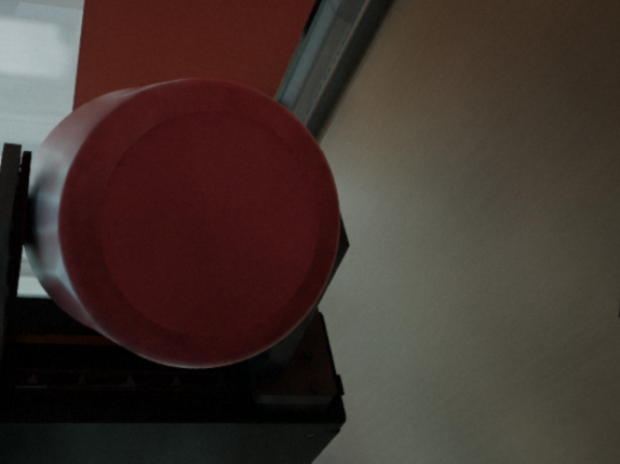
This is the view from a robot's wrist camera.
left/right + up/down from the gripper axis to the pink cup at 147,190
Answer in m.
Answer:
left by 0.020 meters, then down by 0.017 meters
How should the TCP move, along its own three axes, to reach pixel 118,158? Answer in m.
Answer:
left by 0.025 meters, then down by 0.011 meters, then forward by 0.048 meters
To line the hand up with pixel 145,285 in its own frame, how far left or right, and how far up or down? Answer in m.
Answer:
left by 0.020 meters, then down by 0.033 meters
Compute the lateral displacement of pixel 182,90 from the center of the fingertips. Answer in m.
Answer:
left by 0.014 meters
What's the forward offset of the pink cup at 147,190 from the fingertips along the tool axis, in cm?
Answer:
around 4.8 centimeters
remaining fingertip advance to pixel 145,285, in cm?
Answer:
around 4.0 centimeters
